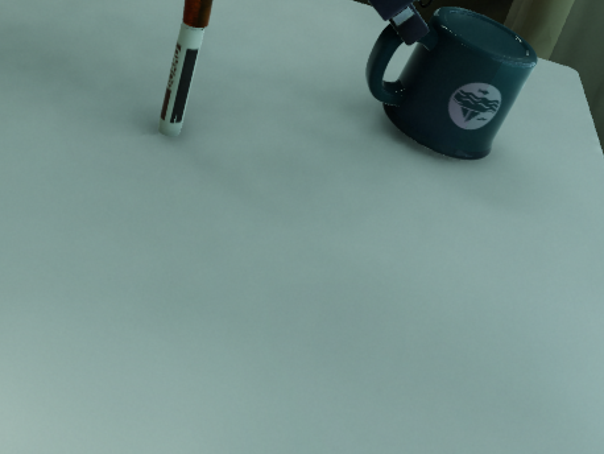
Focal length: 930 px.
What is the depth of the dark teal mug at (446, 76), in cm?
76.0
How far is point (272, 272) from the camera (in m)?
0.592
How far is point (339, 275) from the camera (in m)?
0.607
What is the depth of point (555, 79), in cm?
99.5
